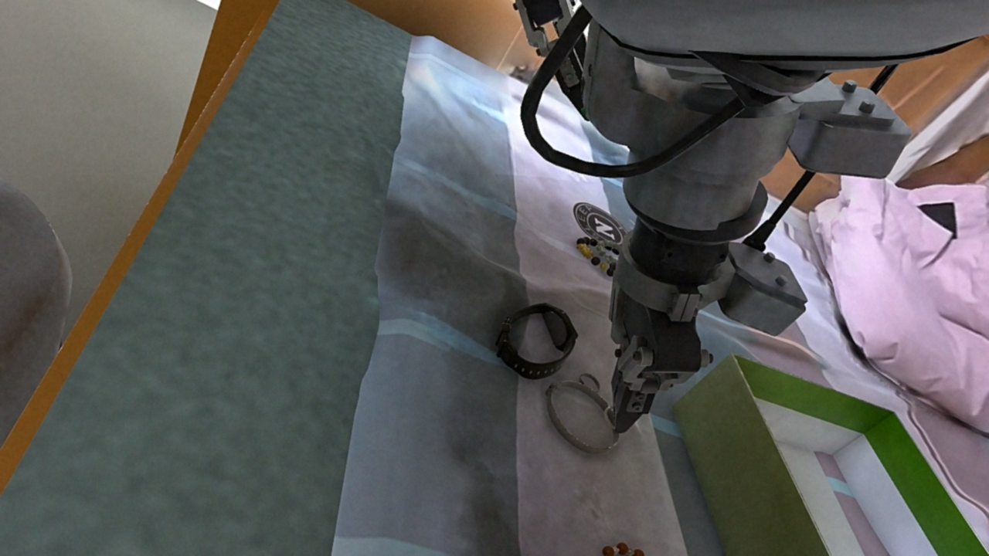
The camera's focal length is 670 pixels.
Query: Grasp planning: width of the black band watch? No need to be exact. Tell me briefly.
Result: Width-wise, the black band watch comes in at 0.05 m.
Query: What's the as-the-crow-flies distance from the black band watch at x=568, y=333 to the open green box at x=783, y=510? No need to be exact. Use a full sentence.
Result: A straight line from the black band watch at x=568, y=333 to the open green box at x=783, y=510 would be 0.19 m long.
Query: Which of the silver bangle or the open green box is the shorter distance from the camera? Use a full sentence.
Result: Of the open green box and the silver bangle, the one nearer the lens is the open green box.
